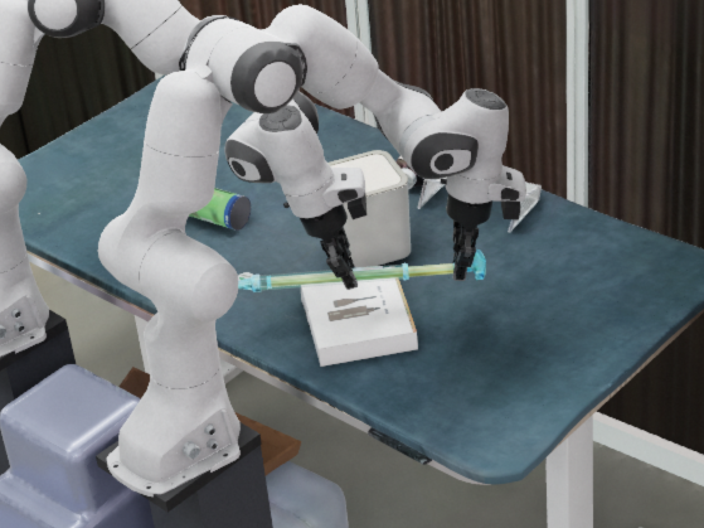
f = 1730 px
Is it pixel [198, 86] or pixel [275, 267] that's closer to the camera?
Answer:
Pixel [198, 86].
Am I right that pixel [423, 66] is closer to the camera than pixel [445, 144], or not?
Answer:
Nope.
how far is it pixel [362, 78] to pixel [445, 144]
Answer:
The distance is about 0.21 meters.
